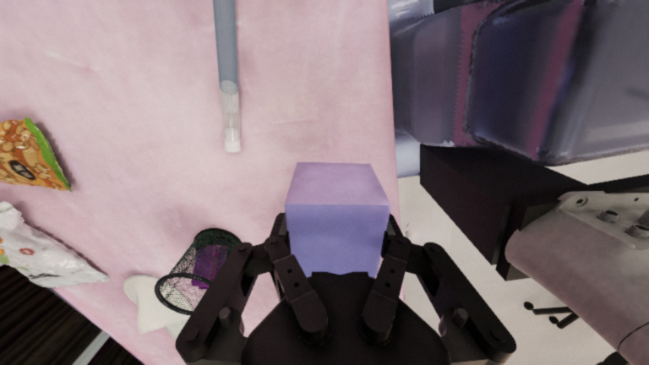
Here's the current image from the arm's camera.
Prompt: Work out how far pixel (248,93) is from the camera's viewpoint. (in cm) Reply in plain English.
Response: Pixel (248,93) appears at a camera distance of 25.1 cm.

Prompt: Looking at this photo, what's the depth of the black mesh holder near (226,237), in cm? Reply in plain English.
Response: The camera's distance to the black mesh holder near (226,237) comes out to 35.4 cm.

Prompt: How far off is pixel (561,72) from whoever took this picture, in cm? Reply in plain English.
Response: Relative to the camera, pixel (561,72) sits at a depth of 23.2 cm.

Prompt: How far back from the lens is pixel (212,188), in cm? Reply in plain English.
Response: Seen from the camera, pixel (212,188) lies at a depth of 31.3 cm.

